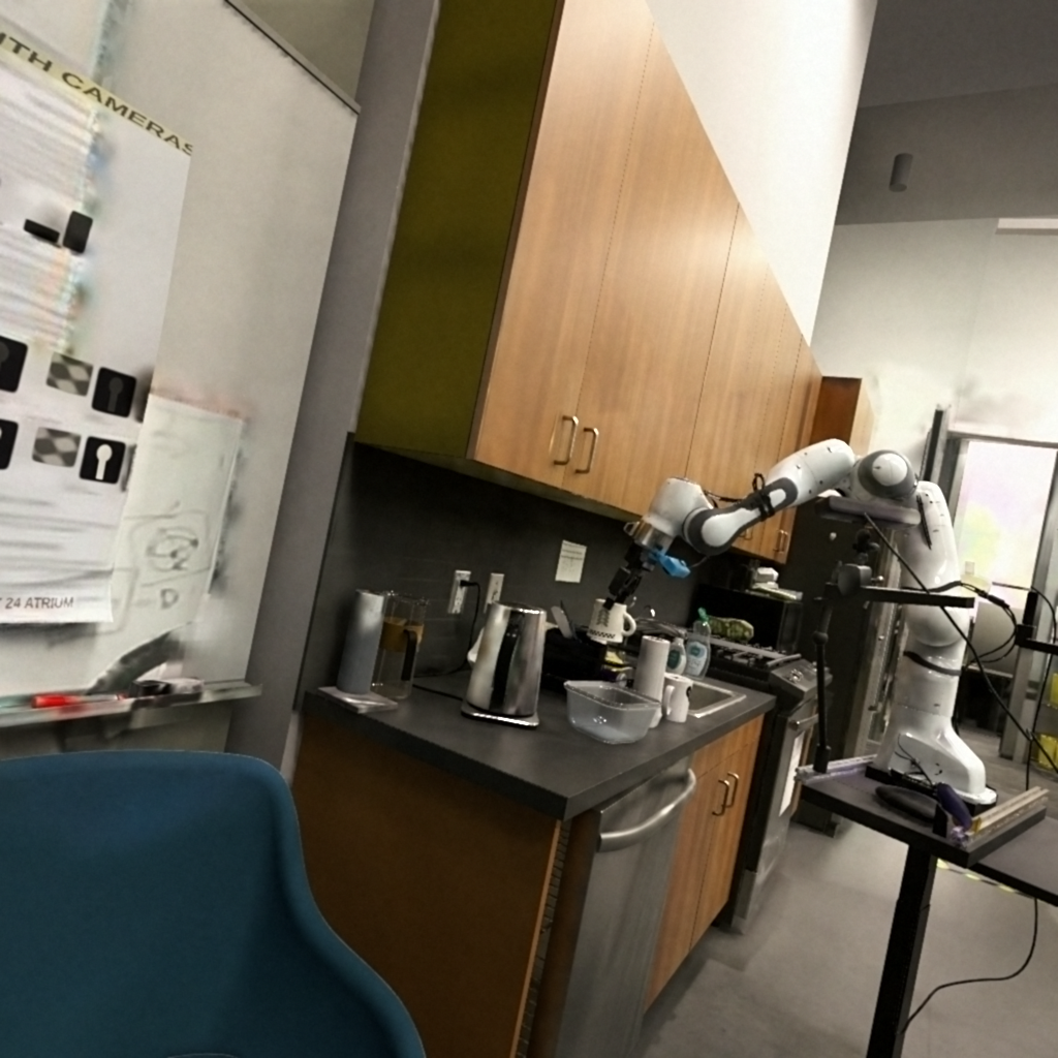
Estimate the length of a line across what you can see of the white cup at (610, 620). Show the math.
Real size ≈ 10.2 cm
Edge pixels: (592, 616), (635, 627)
Apparent size = sqrt((635 - 592)^2 + (627 - 616)^2) = 44 px
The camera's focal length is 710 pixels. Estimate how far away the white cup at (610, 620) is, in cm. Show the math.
Distance from the camera = focal length * real size / apparent size = 710 * 10.2 / 44 = 164.6 cm
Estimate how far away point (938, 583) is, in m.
1.46
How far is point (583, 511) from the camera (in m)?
2.35
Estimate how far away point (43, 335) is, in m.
1.04
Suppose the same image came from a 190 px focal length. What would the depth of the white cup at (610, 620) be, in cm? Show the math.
Distance from the camera = focal length * real size / apparent size = 190 * 10.2 / 44 = 44.0 cm
